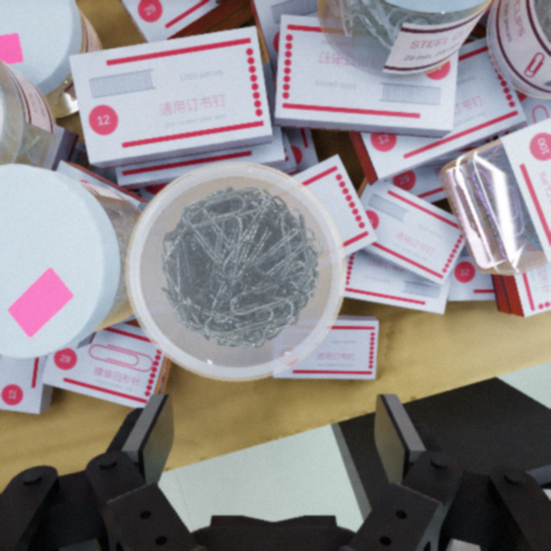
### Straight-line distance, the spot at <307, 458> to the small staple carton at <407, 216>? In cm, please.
114.2 cm

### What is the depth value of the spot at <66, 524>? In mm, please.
120 mm

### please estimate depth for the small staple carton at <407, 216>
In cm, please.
19.1 cm

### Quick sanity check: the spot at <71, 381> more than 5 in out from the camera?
Yes

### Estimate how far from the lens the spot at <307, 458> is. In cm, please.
120.3 cm

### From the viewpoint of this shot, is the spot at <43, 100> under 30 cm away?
Yes

